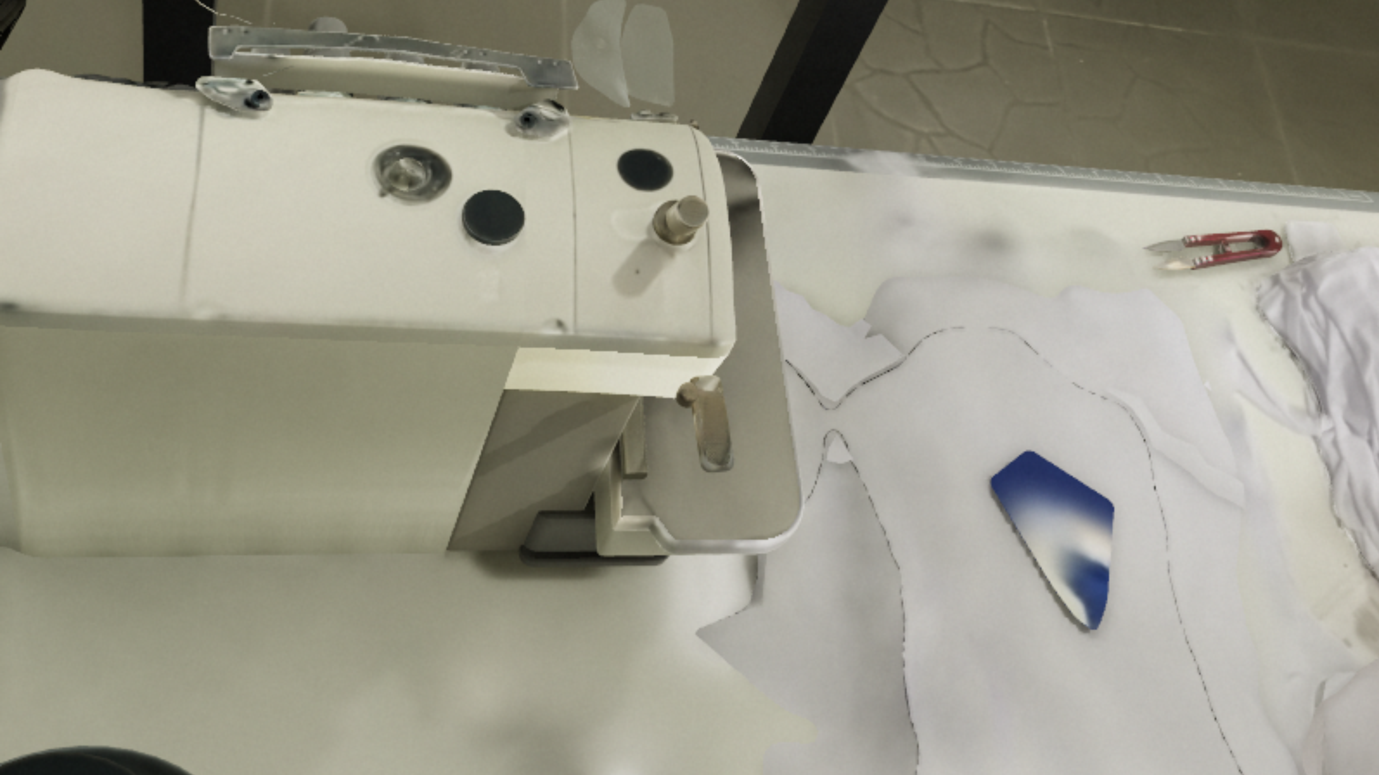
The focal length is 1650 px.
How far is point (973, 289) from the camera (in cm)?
100.9
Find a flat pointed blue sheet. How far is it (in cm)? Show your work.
Position in the image: (1080, 531)
Endpoints: (1023, 451), (1109, 587)
Span in pixels = √((1109 − 1023)² + (587 − 451)²) = 161 px
Actual span ≈ 8.7 cm
Depth = focal length × actual span ÷ span in pixels = 1650 × 8.7 ÷ 161 = 89.2 cm
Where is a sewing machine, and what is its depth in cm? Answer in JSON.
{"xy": [542, 294], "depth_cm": 64.7}
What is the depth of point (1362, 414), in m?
1.047
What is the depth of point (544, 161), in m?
0.679
